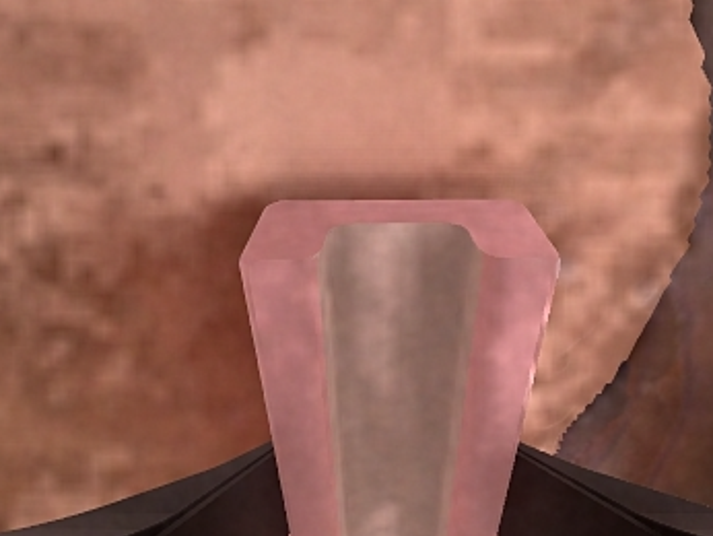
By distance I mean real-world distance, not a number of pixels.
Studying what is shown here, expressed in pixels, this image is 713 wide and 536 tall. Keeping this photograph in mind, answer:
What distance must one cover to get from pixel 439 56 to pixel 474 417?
0.062 metres

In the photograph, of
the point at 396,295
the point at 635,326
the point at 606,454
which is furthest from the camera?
the point at 606,454

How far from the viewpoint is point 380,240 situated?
0.078 metres

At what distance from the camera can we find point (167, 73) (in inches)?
3.60

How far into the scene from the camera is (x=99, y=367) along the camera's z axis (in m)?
0.116

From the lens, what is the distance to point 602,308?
0.115 metres

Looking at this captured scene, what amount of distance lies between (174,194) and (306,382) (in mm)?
51

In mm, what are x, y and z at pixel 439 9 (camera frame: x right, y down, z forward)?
(14, -41, 82)

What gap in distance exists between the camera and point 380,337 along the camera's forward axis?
0.284ft

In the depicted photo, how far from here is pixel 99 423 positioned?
0.413 ft

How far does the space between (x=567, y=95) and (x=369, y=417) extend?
0.072 metres

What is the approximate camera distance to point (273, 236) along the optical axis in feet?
0.240

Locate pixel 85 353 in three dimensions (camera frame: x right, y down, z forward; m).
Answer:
(-0.063, 0.022, 0.114)

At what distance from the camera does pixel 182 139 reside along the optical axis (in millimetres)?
96

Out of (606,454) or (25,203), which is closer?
(25,203)

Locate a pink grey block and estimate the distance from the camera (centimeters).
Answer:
[382,442], 10.0 centimeters

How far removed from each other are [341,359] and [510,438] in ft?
0.110

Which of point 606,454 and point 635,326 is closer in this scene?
point 635,326
